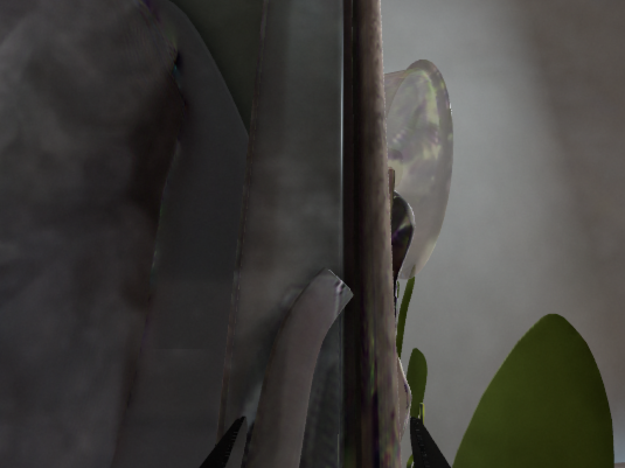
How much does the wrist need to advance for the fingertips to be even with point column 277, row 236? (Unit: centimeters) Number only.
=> 9.1
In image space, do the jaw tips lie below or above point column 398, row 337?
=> below
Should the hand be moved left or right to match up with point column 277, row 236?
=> left
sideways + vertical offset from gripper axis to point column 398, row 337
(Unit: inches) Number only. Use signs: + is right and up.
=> [+2.4, -6.3]
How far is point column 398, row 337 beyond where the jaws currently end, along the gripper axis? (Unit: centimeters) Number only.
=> 27.4
